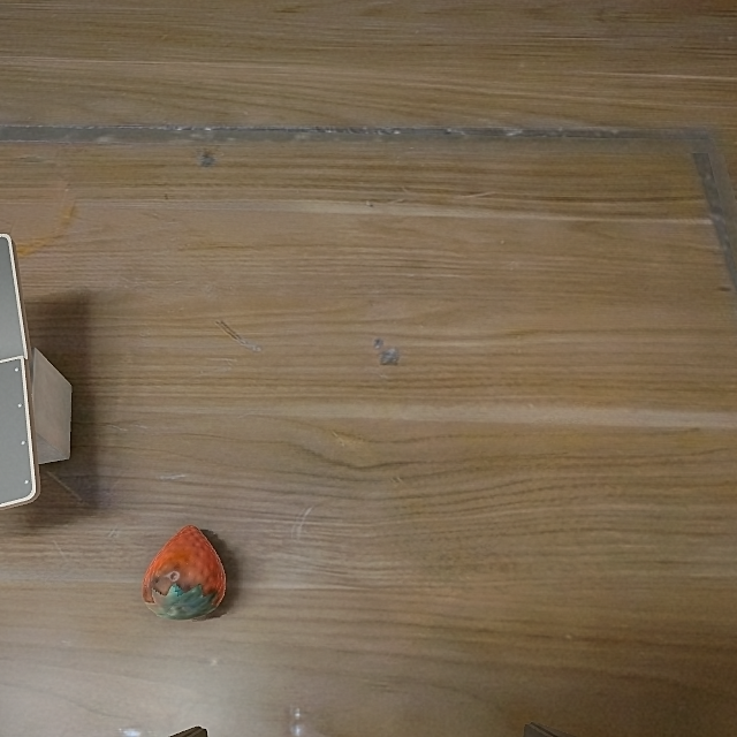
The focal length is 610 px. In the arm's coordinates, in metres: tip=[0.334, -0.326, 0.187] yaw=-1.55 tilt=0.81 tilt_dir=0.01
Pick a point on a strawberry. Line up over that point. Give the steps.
Strawberry: pixel (165, 590)
Spot straight below the gripper: (362, 711)
Offset right in the picture: about -0.101 m
Offset up in the picture: about 0.056 m
Picture right, in the arm's axes = (cos(yaw), sin(yaw)) = (cos(-1.55), sin(-1.55)) = (0.021, -1.000)
Picture up, in the arm's axes = (-sin(yaw), cos(yaw)) = (1.000, 0.021)
Move = offset right * picture right + offset up * picture up = -0.101 * (0.021, -1.000) + 0.056 * (1.000, 0.021) = (0.054, 0.102) m
New position = tip + move = (0.334, -0.326) + (0.054, 0.102) = (0.388, -0.224) m
Distance to move = sqrt(0.054^2 + 0.102^2) = 0.115 m
Lined up to begin with (within 0.02 m)? 0.115 >= 0.02, so no
